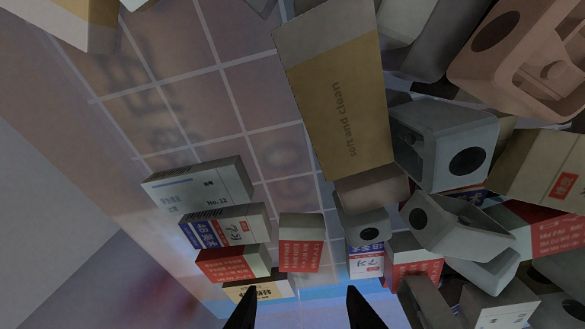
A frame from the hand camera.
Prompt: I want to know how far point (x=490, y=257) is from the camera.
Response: 6.3 cm

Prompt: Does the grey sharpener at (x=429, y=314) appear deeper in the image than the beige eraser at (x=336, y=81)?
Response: yes

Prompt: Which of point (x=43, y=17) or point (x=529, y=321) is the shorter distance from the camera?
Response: point (x=43, y=17)

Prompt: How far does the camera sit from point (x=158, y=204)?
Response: 9.1 cm

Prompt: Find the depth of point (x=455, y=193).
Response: 7.3 cm

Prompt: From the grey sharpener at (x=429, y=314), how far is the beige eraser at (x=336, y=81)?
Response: 11.5 cm

